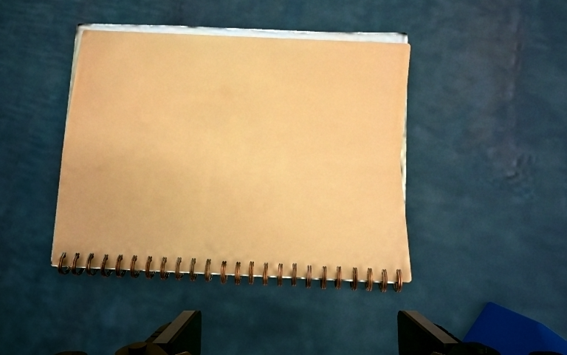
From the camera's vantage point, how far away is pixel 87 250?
0.186 m

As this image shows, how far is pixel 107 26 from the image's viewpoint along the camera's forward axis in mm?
203

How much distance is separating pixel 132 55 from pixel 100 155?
6.6cm

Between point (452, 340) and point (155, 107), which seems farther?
point (155, 107)

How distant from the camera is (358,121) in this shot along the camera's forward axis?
7.58 inches

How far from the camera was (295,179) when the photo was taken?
0.620 ft

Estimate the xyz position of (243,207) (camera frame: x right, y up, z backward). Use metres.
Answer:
(-0.024, -0.018, -0.187)

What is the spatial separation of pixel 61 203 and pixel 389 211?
19.5 centimetres

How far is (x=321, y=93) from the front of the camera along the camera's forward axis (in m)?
0.195

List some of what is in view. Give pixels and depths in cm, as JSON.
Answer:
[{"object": "notebook", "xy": [166, 154], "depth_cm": 19.2}]

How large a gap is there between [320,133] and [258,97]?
0.045 metres

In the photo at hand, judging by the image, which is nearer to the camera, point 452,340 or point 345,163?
point 452,340

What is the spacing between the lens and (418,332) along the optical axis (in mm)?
116

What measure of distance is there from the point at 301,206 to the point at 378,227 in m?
0.046

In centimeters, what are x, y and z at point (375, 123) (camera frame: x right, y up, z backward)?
(5.6, 3.2, -19.2)

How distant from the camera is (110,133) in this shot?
0.636ft

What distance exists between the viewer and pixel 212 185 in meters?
0.189
